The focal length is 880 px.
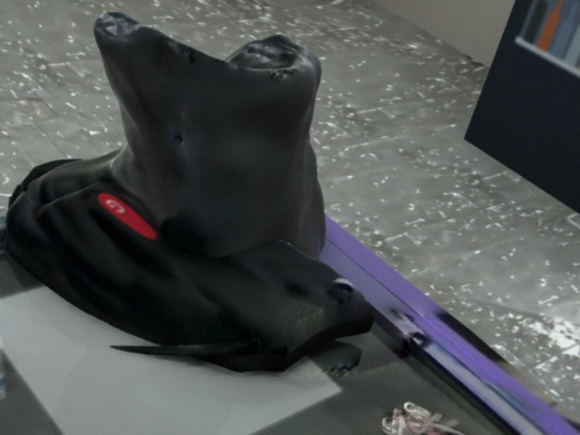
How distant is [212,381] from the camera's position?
86.5 centimetres

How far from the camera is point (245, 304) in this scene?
2.861ft

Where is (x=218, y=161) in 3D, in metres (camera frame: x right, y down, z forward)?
(-0.069, -0.054, 0.854)

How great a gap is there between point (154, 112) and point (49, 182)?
0.199 meters

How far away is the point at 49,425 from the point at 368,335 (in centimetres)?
36.5

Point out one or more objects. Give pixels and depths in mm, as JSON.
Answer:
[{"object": "black cloth", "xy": [319, 306], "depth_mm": 896}]

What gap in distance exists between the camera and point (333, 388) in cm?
89.5

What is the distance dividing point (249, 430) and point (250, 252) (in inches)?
7.23

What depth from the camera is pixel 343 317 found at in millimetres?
917

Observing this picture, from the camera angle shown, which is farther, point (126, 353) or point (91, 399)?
point (126, 353)

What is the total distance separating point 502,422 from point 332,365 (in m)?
0.182

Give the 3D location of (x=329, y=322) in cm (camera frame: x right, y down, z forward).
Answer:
(4.0, 10.7, 90.5)

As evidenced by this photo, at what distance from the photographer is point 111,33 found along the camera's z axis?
0.822 metres

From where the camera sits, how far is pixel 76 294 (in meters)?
0.904

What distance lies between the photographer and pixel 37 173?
1.000 m

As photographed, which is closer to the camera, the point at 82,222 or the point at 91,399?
the point at 91,399

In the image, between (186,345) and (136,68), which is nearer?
(136,68)

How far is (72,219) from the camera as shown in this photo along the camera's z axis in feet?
2.969
